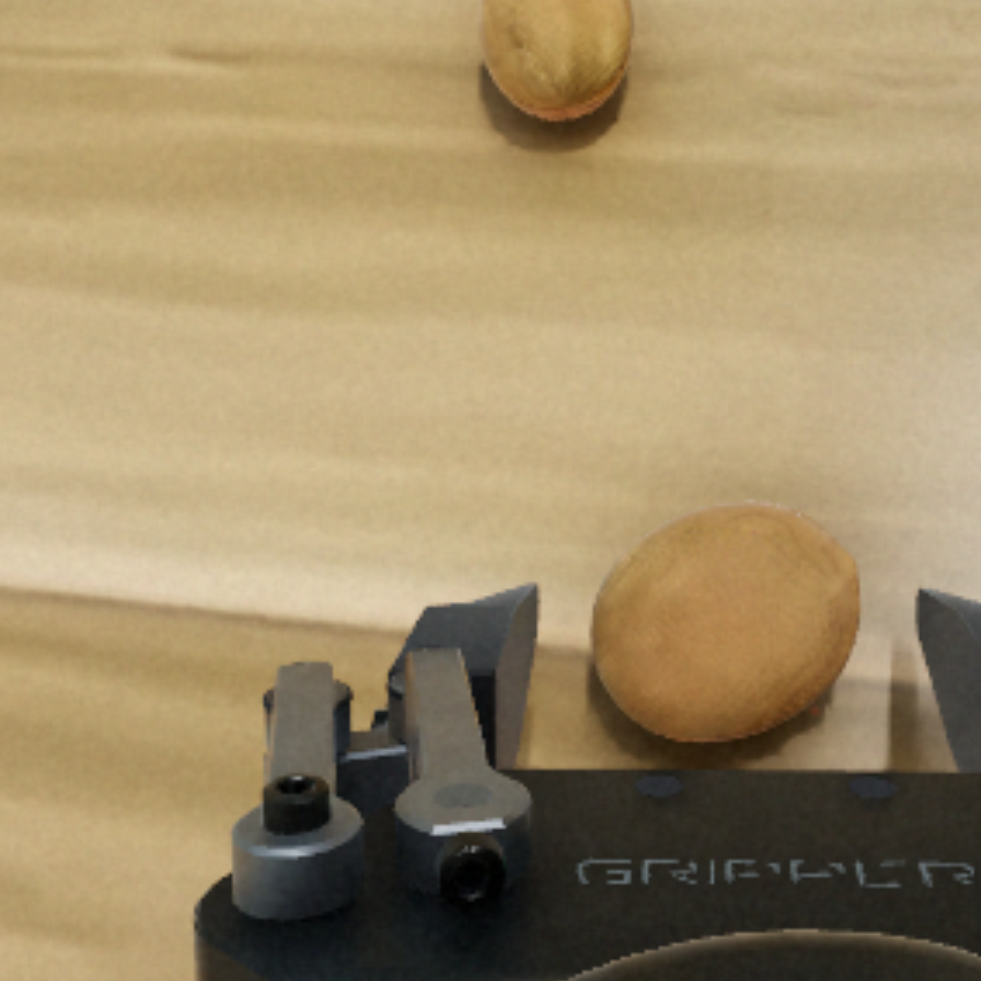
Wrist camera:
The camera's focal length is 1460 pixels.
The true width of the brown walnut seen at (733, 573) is 4 centimeters.
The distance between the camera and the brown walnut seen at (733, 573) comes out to 22 centimeters.
